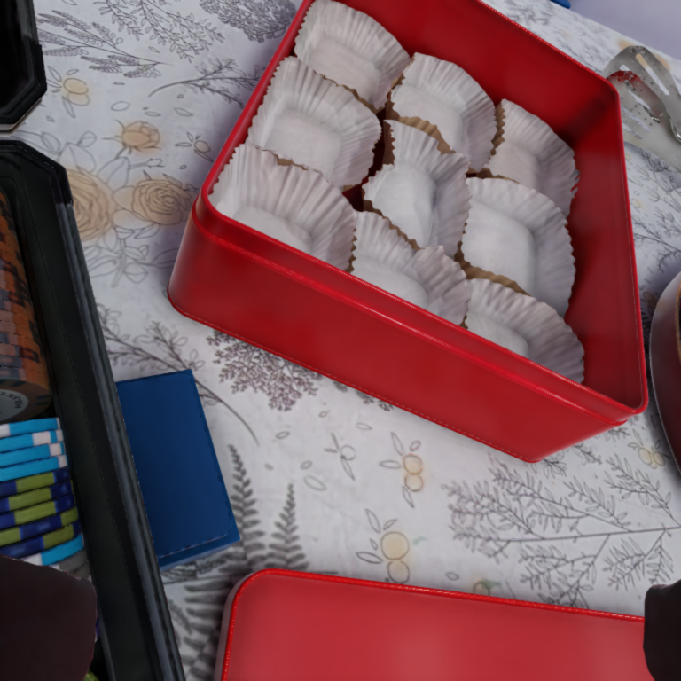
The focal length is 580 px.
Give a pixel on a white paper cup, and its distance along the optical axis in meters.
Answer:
(439, 107), 0.389 meters

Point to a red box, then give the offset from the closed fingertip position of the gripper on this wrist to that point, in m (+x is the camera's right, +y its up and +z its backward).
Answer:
(346, 308), offset (-0.002, 0.048, -0.126)

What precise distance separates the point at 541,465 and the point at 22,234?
9.65 inches

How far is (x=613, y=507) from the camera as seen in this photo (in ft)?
0.96

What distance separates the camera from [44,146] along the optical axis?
254 mm

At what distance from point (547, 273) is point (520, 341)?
5.1 centimetres

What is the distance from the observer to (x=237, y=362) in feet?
0.80

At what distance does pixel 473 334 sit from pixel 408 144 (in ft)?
0.56

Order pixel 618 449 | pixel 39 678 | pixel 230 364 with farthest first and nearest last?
pixel 618 449, pixel 230 364, pixel 39 678

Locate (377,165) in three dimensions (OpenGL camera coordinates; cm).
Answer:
(2.2, 10.2, -33.7)

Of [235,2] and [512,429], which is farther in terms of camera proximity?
[235,2]

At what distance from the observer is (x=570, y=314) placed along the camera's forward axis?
1.040ft

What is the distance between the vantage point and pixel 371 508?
23.8 cm

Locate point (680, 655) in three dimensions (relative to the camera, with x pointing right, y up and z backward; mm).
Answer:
(48, -44, -81)

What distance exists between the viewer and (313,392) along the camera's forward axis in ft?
0.83

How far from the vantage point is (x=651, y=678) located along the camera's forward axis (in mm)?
252

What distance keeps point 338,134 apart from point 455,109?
108 millimetres

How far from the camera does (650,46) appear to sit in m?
0.63

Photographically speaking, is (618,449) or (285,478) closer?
(285,478)
